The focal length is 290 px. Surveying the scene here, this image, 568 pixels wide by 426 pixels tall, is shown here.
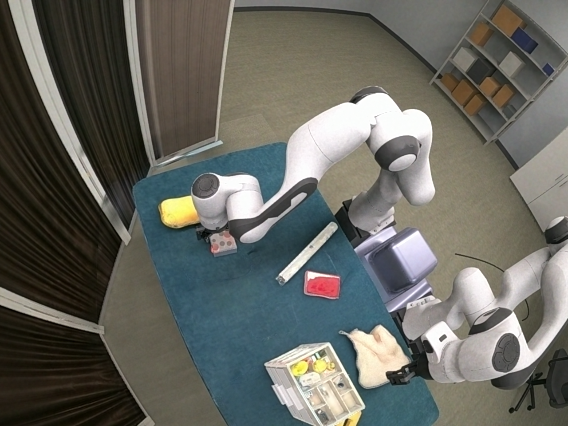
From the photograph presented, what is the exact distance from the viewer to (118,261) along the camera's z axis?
146.9cm

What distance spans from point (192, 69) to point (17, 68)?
1061 millimetres

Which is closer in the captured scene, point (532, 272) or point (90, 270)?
point (532, 272)

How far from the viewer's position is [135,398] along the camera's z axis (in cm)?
116.0

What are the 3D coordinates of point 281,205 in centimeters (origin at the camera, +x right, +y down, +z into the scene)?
(-0.6, -1.6, 62.7)

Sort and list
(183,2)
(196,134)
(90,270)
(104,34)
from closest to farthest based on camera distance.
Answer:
(104,34), (183,2), (90,270), (196,134)

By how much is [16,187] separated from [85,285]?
696mm

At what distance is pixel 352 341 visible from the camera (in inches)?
34.95

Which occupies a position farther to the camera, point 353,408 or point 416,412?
point 416,412

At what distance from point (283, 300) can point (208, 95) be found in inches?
52.70

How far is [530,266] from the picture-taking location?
60.3cm

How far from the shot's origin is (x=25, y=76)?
476 mm

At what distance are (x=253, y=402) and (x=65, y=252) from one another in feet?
2.91

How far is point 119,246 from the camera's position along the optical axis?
1.47m

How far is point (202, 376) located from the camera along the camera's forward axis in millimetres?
755

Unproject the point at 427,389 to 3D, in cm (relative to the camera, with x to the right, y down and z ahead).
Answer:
(56.0, 69.0, 87.4)

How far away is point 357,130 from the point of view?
0.54 meters
